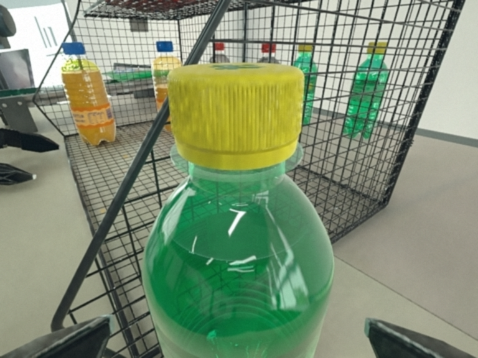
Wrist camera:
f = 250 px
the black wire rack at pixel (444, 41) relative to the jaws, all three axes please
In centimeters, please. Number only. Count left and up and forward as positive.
[-16.5, 12.9, 15.1]
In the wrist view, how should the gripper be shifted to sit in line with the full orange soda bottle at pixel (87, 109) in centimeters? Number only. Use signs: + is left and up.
[24.9, 9.8]
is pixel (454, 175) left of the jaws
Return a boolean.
False
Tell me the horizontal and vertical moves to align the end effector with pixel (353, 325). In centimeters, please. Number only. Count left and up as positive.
[-7.6, -7.0]
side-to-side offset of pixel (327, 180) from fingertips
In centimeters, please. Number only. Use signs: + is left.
-11.5
